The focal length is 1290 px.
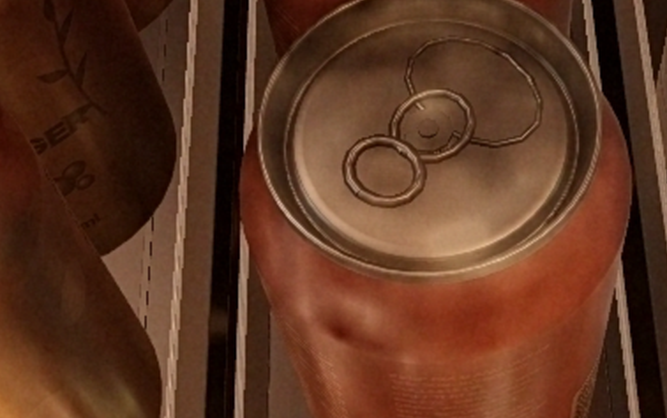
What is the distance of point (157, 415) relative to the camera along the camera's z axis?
300 millimetres

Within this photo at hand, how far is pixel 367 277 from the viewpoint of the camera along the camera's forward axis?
193mm

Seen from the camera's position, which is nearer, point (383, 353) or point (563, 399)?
point (383, 353)

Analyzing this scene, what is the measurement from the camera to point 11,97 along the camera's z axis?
0.261 m

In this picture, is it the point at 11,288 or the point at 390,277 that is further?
the point at 11,288

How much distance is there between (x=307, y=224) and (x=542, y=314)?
39 mm

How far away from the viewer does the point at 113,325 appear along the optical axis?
0.869 ft

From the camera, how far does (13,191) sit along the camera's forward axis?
0.217 m

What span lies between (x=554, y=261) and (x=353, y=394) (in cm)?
4.9

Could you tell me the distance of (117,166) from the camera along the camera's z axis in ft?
0.993

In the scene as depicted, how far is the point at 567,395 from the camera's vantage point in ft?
0.793

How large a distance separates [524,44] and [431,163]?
2.9cm

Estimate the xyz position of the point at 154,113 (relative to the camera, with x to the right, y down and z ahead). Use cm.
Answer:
(-4.4, -2.3, 31.4)

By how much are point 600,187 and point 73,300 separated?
0.101m

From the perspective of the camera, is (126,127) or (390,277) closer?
(390,277)

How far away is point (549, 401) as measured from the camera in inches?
9.26

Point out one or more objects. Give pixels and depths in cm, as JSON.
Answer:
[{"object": "red can", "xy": [387, 231], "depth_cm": 19.6}]

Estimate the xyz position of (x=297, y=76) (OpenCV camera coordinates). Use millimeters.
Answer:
(-6, -22, 212)
